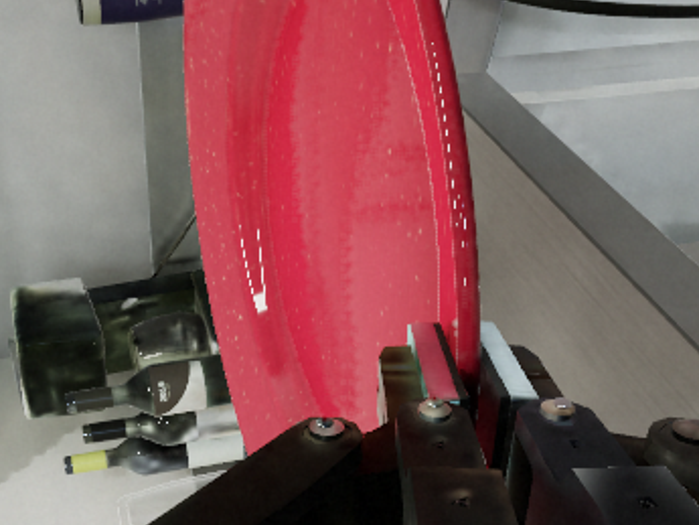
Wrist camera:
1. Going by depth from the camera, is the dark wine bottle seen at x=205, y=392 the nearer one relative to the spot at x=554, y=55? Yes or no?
No
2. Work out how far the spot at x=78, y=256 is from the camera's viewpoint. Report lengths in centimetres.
I'd say 126.6 cm.
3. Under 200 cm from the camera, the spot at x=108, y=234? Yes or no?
Yes
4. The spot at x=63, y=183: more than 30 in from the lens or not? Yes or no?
Yes
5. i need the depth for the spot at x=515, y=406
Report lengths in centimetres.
13.5 cm.
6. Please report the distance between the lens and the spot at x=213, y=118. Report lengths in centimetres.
It's 34.7 cm away.
